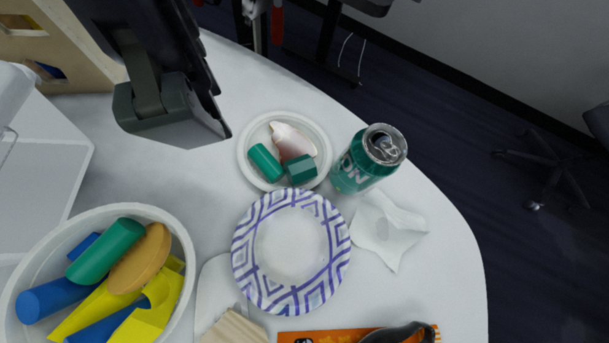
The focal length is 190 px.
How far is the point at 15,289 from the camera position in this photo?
0.548 feet

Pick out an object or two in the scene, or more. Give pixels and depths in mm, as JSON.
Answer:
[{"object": "crumpled paper tissue", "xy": [380, 206], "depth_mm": 282}, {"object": "green block", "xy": [305, 168], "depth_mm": 274}, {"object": "chair", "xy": [598, 122], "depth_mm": 972}, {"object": "green soda can", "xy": [355, 165], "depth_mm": 223}]

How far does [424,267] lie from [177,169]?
403mm

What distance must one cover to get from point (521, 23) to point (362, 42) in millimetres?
988

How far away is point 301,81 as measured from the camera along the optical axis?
38.4 centimetres

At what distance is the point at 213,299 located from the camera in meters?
0.234

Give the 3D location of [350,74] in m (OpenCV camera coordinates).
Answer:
(0.330, -0.697, 1.369)

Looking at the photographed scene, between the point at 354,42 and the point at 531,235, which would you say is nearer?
the point at 531,235

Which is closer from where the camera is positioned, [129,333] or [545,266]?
[129,333]

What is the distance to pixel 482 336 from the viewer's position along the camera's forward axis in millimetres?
273

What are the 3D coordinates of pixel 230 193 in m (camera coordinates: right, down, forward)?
(-0.111, 0.032, 0.284)

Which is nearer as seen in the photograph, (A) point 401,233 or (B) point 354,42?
(A) point 401,233

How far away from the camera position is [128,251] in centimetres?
20.4

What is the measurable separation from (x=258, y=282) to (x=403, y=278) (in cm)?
21.1

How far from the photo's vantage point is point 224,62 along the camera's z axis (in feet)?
1.210

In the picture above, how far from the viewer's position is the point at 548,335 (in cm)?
103.1

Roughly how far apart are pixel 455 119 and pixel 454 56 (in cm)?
49.0

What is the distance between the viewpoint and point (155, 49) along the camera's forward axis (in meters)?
0.078
